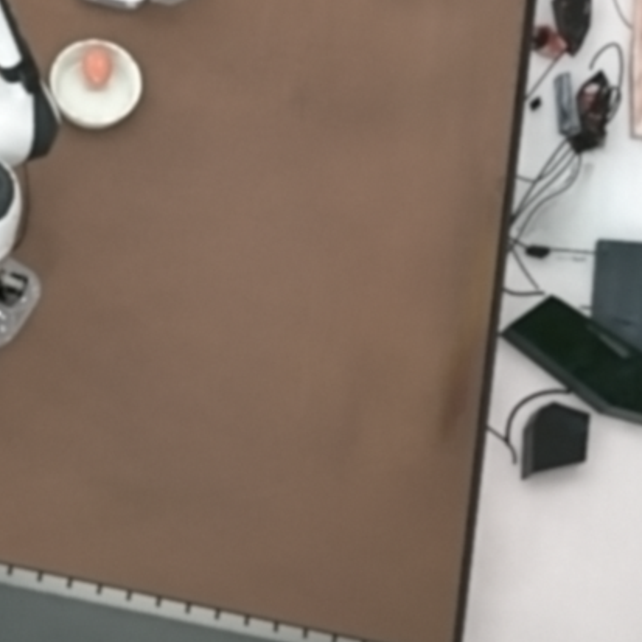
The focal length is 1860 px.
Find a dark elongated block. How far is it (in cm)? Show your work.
Position in the image: (566, 348)
Opposite edges: (569, 389), (609, 330)
Span in pixels = sqrt((609 - 569)^2 + (389 - 330)^2) = 71 px
True span: about 9.8 cm
Distance = focal length * true span / span in pixels = 1860 * 9.8 / 71 = 256.7 cm
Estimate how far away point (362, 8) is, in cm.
262.1
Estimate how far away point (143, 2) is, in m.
2.570
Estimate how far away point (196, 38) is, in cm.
256.2
